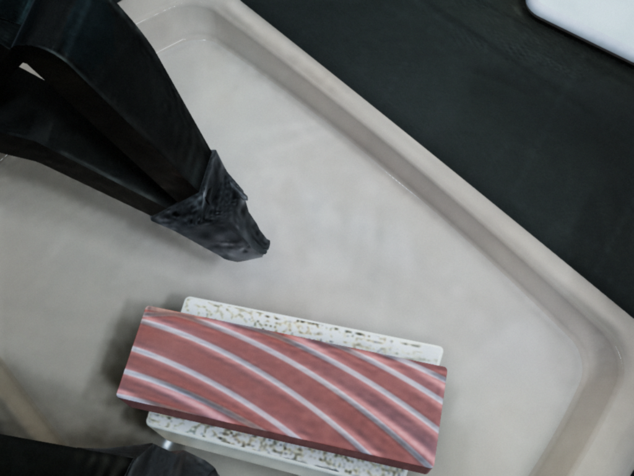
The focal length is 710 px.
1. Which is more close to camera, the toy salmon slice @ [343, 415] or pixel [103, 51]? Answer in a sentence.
Of the toy salmon slice @ [343, 415] and pixel [103, 51], nearest the camera position is pixel [103, 51].
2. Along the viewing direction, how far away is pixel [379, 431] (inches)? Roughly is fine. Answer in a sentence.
The image puts pixel [379, 431] at a depth of 6 inches.
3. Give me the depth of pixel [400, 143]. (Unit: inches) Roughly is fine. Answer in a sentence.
Pixel [400, 143] sits 9 inches from the camera.
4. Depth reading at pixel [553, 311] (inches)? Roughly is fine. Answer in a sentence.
The estimated depth of pixel [553, 311] from the camera is 8 inches.
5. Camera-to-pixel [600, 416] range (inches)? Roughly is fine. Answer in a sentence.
The camera's distance to pixel [600, 416] comes out to 8 inches.
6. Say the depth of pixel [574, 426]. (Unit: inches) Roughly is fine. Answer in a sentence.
Pixel [574, 426] sits 8 inches from the camera.
